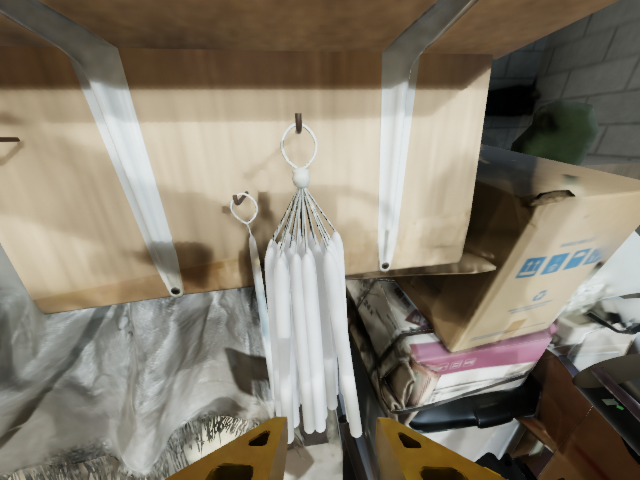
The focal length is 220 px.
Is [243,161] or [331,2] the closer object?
[331,2]

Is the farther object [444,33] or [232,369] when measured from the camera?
[232,369]

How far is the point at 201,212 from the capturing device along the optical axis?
18.5 centimetres

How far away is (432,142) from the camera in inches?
7.56

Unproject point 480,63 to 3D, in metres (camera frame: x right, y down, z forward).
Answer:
(0.127, -0.140, 0.177)

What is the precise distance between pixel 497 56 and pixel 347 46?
0.128 m

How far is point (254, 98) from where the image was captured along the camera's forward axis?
0.163 metres

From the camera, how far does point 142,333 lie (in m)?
0.222

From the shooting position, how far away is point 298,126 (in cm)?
10.2

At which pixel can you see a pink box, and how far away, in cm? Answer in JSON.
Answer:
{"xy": [434, 373], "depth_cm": 48.2}

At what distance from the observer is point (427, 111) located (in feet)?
0.601

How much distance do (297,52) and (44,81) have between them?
0.166 metres

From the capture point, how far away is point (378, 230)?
21.1 cm

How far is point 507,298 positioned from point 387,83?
0.464m

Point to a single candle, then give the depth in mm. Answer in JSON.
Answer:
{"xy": [258, 284], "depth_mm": 202}

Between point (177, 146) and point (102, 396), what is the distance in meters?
0.334

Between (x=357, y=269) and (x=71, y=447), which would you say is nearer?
(x=357, y=269)

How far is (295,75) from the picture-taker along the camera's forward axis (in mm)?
162

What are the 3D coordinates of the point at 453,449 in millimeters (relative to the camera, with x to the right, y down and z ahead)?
(385, 604, 643)
